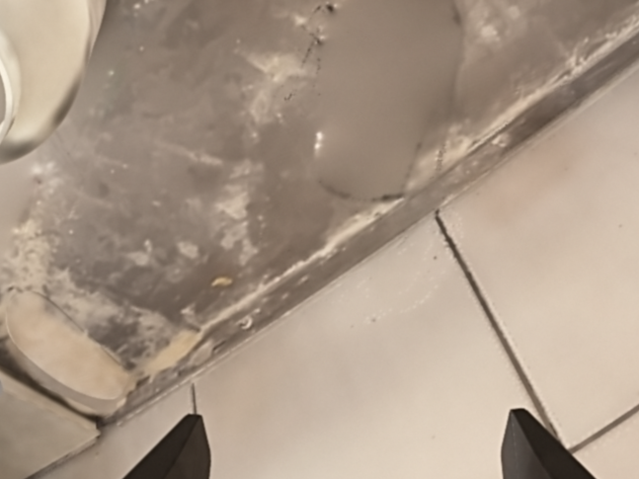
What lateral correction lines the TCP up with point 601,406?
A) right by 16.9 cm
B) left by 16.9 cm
A
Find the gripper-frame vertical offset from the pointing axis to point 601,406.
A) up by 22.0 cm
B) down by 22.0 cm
B
